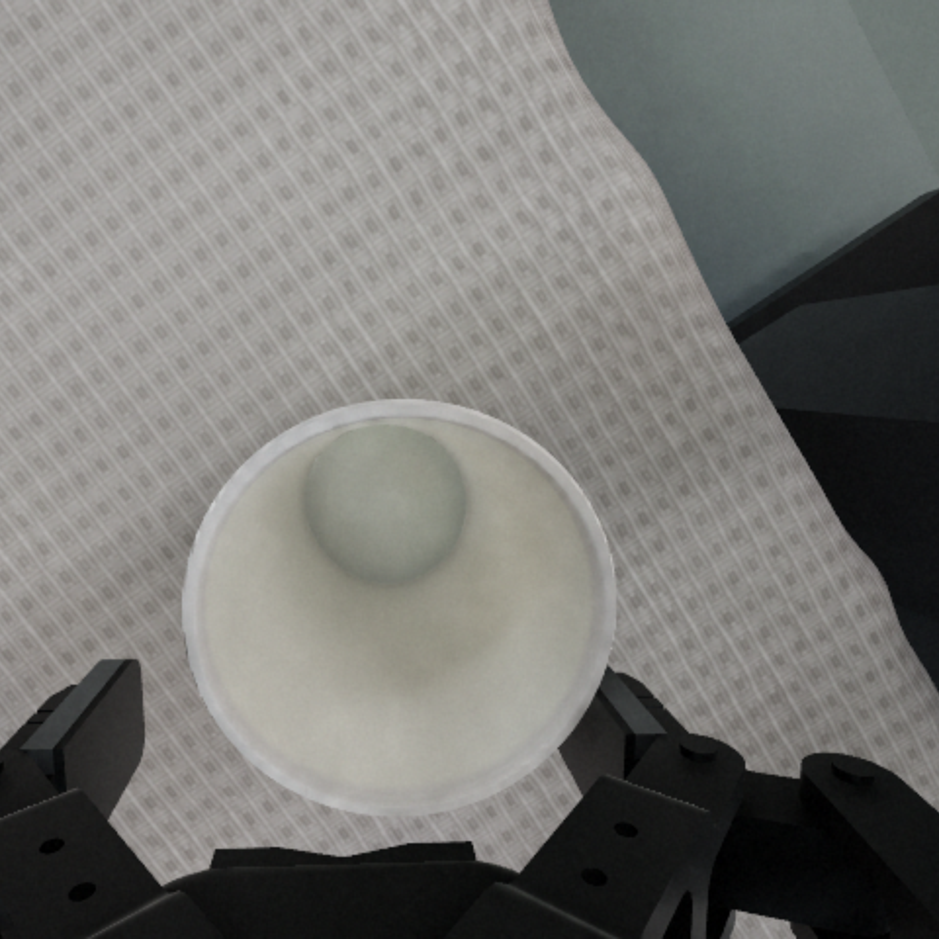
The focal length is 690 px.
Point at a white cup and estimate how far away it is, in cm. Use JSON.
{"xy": [415, 634], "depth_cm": 18.3}
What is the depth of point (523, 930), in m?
0.06
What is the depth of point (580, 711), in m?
0.12
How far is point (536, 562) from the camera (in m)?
0.15
